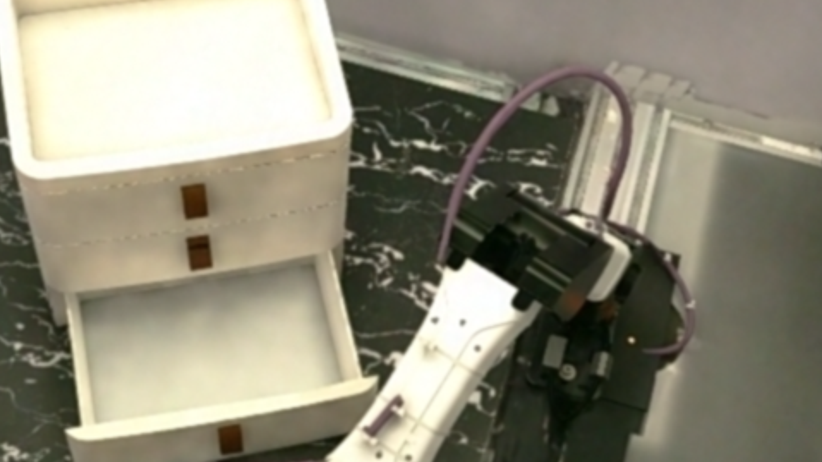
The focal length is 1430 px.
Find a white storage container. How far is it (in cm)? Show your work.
Location: (124, 167)
Edges: (30, 227), (346, 185)
Size in pixels = √((346 - 30)² + (227 - 185)²) = 319 px
Actual size ≈ 26.5 cm
Depth = focal length × actual size / size in pixels = 1430 × 26.5 / 319 = 118.8 cm
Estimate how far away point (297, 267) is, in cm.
137.6
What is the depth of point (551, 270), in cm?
93.2
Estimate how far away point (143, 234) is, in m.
1.209
